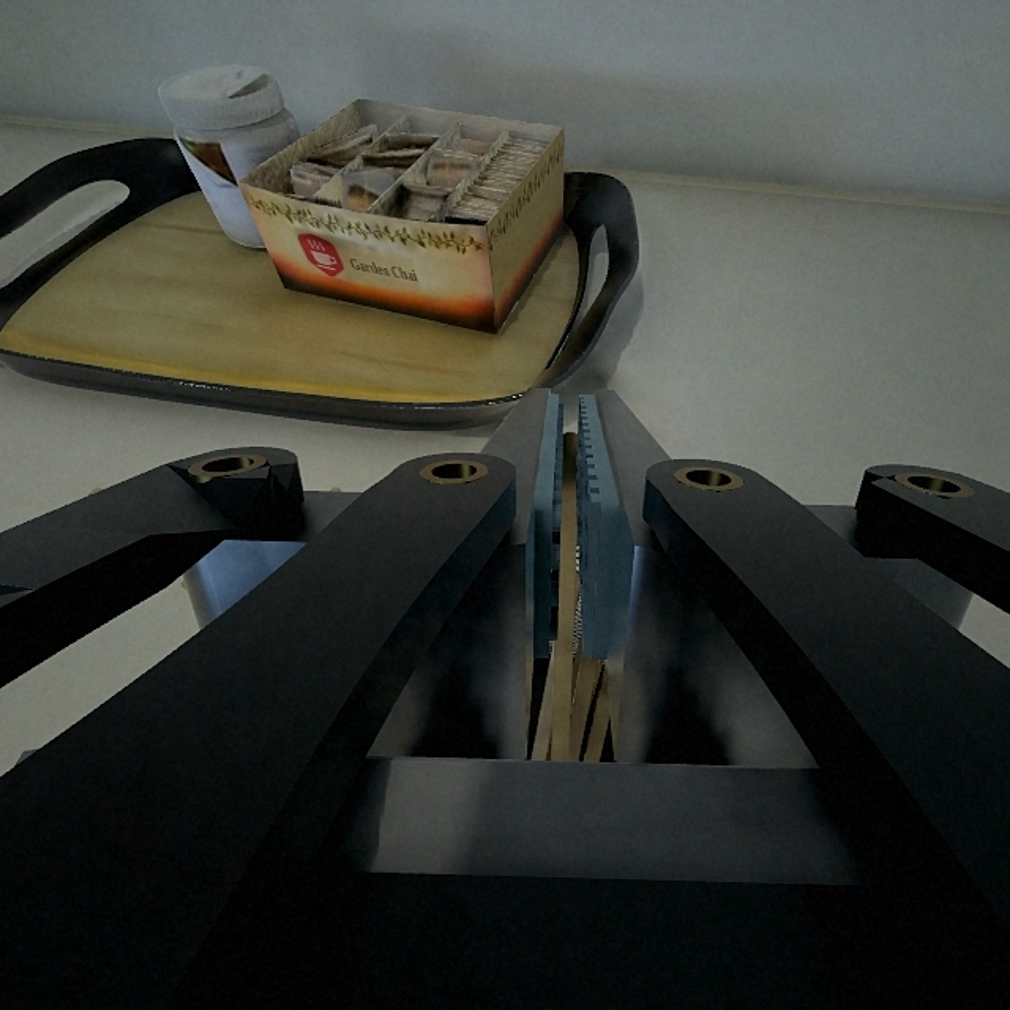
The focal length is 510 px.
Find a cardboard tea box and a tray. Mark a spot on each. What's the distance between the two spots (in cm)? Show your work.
Cardboard tea box: pixel (354, 246), depth ≈ 31.3 cm
Tray: pixel (218, 338), depth ≈ 33.9 cm
Offset in the image plane ≈ 11.1 cm
Depth offset = 33.9 − 31.3 = 2.6 cm
Distance = √(offset in the image plane² + depth offset²) = √(11.1² + 2.6²) = 11.4 cm
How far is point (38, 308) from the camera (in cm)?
35.6
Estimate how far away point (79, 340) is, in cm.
33.8
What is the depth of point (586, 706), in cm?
14.9
